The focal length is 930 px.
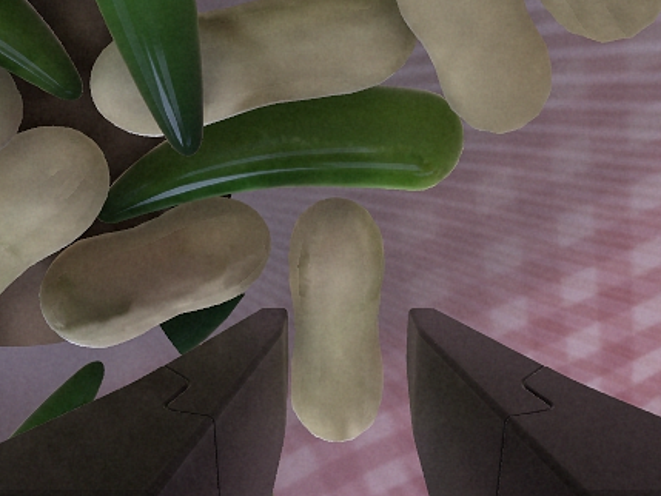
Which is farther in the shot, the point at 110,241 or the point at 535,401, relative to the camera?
the point at 110,241

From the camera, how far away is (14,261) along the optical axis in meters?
0.121

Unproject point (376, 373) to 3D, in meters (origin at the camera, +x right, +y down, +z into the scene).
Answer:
(0.007, 0.020, 0.147)

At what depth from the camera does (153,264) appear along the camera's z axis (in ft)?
0.424

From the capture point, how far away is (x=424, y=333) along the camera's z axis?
0.411 ft

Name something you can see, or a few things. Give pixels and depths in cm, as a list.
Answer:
- green pepper [133, 11]: 10.0 cm
- peanut [96, 285]: 12.8 cm

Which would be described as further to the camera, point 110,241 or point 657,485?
point 110,241

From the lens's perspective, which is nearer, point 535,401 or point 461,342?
point 535,401

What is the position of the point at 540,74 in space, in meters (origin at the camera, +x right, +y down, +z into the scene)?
(0.027, -0.023, 0.121)

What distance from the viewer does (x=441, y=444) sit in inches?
4.63

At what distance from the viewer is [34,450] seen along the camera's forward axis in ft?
0.265

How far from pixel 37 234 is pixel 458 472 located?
0.060 metres

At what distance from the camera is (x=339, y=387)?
0.144m

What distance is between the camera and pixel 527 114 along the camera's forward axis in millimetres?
124

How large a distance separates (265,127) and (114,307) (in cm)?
3.3

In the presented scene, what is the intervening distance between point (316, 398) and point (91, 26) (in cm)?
6.5

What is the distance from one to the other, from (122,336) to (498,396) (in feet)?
0.195

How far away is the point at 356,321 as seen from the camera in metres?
0.140
